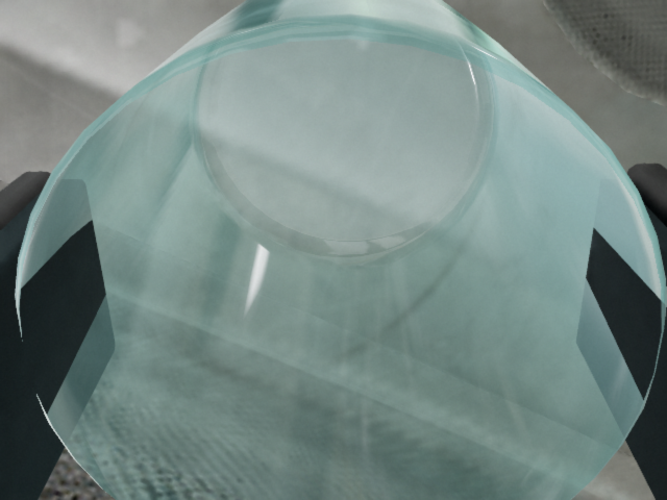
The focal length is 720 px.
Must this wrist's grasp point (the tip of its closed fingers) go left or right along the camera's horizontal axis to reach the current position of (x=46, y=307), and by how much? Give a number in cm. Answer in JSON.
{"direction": "left", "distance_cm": 2.7}

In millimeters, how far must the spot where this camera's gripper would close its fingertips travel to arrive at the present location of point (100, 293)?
27

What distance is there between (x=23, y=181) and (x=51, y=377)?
0.066ft

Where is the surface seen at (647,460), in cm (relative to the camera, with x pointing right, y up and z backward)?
(2.7, -1.8, -6.3)

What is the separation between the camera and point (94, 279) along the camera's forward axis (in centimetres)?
7.8

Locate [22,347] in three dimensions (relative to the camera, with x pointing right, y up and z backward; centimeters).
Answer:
(-2.6, -0.8, -6.1)

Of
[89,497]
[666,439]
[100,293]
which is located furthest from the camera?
[89,497]

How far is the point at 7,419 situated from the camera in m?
0.058

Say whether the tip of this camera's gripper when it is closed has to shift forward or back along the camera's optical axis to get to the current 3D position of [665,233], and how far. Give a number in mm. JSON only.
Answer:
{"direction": "back", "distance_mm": 18}

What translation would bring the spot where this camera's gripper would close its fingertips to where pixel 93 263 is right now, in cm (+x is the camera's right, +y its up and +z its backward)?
(-2.7, 0.0, 0.2)

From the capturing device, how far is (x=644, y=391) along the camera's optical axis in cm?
6.3

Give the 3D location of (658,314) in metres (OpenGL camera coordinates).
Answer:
(0.027, -0.005, -0.060)

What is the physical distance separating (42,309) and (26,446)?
0.039 ft

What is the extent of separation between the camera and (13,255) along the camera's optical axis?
0.059 m

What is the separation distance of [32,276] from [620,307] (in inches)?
2.14

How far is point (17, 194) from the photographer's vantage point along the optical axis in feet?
0.228

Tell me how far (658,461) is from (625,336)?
1.2cm

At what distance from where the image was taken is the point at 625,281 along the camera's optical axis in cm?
6.7

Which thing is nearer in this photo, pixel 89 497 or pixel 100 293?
pixel 100 293

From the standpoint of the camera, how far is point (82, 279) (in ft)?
0.245

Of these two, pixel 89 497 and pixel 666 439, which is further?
pixel 89 497

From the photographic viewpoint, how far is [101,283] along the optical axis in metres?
0.080

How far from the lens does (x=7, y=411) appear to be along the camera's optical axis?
0.058m

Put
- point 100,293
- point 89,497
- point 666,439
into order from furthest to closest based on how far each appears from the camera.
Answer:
point 89,497 > point 100,293 > point 666,439

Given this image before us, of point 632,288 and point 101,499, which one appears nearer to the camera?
point 632,288
